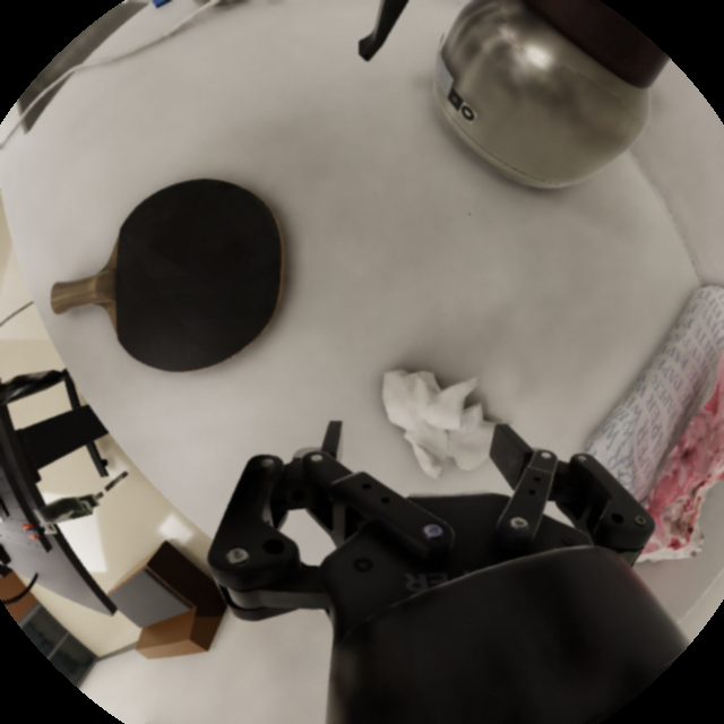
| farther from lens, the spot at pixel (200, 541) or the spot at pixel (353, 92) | spot at pixel (200, 541) |
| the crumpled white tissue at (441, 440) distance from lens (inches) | 8 |
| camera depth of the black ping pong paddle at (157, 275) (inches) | 7 |
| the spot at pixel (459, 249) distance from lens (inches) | 8 |
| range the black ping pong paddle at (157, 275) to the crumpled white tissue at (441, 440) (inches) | 10 |
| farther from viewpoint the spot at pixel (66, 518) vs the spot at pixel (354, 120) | spot at pixel (66, 518) |
